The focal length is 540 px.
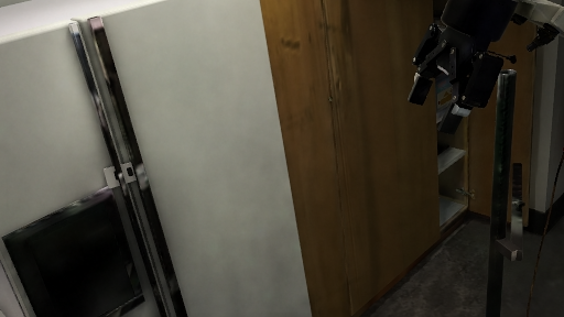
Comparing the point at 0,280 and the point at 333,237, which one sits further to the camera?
the point at 333,237

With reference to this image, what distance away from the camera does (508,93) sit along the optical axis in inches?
33.46

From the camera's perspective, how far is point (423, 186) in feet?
8.601

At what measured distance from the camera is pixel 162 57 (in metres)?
1.335

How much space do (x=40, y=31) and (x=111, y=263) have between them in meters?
0.585

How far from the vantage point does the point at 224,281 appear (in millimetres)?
1651

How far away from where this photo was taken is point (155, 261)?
1460 millimetres

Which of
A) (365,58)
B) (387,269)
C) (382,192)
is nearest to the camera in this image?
(365,58)

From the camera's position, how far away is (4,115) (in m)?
1.116

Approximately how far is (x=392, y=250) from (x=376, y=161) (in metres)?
0.508

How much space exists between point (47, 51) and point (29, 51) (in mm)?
38

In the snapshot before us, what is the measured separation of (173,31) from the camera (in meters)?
1.340

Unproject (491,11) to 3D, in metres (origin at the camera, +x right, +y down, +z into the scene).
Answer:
(0.233, -0.163, 0.598)

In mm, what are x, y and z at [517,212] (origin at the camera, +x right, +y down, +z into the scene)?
(456, 106, 1048)

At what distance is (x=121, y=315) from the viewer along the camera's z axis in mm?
1412

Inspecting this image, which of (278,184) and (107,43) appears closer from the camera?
(107,43)

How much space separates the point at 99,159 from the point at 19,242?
0.252m
